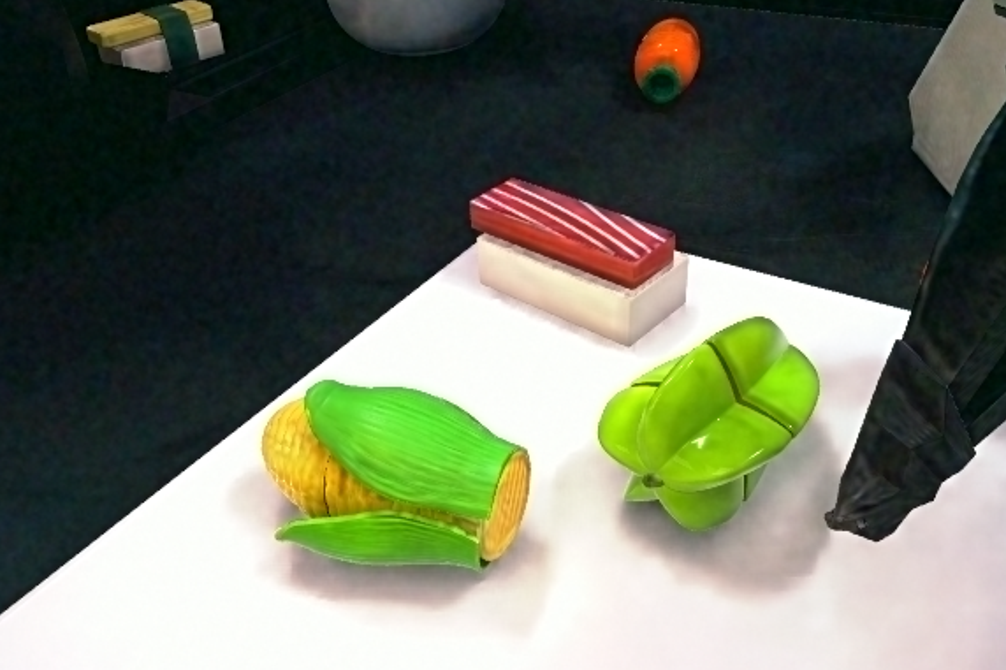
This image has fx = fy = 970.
[request] The red striped block @ (565,220), length end to end? [millimetres] Just the number.
[reply] 77
[request] Need depth of the grey pot @ (442,16) from the camera. [millimetres] Just the number.
[reply] 582
